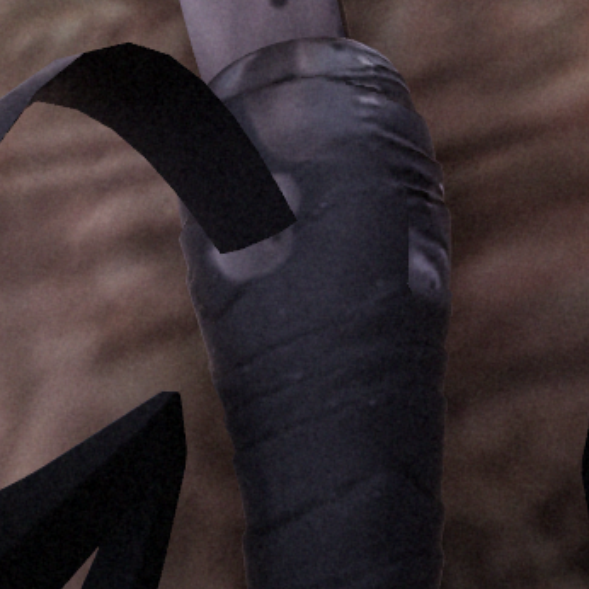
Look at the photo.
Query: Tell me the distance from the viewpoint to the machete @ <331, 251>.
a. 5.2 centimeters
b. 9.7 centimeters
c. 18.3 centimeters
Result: b.
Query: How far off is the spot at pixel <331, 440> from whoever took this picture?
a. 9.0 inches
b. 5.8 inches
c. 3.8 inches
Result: c.
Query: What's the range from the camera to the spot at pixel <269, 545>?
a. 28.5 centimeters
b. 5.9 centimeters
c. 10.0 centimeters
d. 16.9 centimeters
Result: c.
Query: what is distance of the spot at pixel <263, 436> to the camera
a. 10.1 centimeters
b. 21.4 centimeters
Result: a.
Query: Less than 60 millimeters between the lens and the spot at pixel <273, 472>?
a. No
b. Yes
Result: a.
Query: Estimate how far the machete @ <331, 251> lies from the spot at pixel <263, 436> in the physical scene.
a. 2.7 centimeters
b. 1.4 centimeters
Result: a.
